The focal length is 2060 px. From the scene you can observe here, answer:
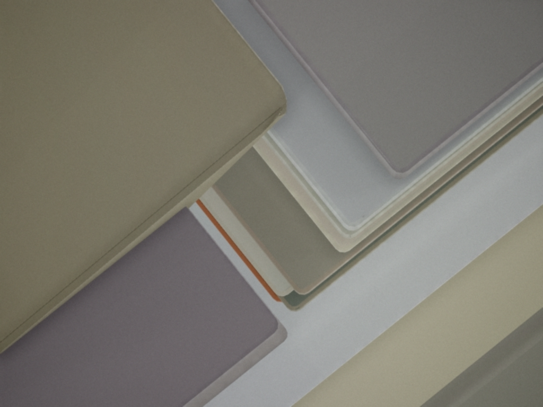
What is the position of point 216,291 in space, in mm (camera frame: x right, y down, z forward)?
(-16, 25, 591)

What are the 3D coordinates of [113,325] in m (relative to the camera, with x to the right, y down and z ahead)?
(-0.045, 0.035, 0.591)

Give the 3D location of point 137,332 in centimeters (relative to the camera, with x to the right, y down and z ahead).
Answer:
(-3.8, 3.7, 59.0)

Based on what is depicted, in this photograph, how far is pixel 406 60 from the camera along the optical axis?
0.56m

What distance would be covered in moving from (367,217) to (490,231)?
5.31 inches

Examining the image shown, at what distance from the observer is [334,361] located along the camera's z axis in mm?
704

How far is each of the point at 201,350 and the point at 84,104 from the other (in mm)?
78

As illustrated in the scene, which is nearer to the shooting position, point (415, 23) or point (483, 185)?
point (415, 23)

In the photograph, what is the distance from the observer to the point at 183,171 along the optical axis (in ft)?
1.87

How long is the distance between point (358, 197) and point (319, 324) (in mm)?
132

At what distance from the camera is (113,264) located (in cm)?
59.2

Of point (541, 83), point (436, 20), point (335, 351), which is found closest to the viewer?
point (436, 20)

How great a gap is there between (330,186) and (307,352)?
0.14 meters

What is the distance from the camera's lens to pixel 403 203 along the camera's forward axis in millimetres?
615

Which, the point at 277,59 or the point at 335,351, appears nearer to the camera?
the point at 277,59

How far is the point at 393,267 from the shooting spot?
70.6cm

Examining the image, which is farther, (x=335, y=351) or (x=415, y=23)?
(x=335, y=351)

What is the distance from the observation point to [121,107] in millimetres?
572

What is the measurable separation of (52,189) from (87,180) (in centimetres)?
1.0

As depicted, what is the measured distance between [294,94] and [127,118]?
48mm

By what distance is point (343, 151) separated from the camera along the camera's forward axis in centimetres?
58.1

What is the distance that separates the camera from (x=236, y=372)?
647 mm

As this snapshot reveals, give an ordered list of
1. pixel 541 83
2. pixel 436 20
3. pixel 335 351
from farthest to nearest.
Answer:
pixel 335 351 > pixel 541 83 > pixel 436 20
